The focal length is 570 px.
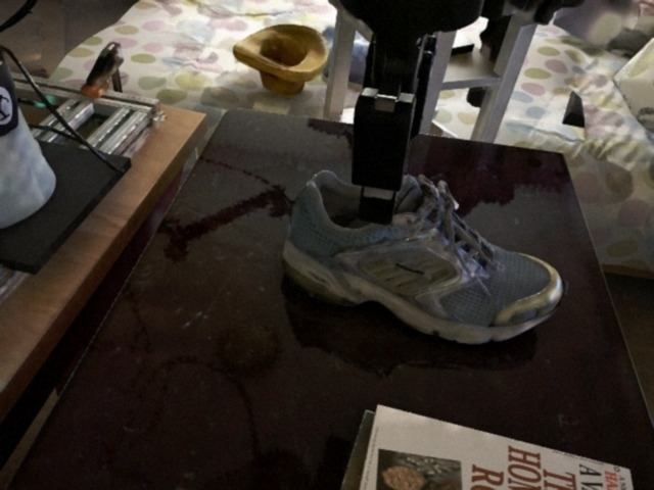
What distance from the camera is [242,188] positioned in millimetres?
677

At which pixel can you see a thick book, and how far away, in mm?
(355, 474), 391 mm

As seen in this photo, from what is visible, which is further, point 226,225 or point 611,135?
point 611,135

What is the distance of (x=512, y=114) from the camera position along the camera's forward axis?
1704 millimetres

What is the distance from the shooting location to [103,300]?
0.658 metres

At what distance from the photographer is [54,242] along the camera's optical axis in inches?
21.20

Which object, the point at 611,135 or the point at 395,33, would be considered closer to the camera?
the point at 395,33

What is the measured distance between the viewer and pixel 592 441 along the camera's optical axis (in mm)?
458

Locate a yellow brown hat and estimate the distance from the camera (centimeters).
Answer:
(291, 58), 176.1 centimeters

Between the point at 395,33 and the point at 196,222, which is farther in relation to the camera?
the point at 196,222

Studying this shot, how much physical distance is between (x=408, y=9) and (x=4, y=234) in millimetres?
452

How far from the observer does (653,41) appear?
177.4 centimetres

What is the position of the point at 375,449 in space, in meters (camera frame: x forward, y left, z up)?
(0.387, -0.033, -0.140)

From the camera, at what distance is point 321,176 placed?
1.726ft

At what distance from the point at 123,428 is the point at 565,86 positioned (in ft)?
6.239

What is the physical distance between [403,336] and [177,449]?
0.219m

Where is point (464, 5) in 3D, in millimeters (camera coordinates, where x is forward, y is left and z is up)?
(269, -65, 114)

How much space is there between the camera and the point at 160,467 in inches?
16.25

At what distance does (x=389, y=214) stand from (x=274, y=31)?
5.002ft
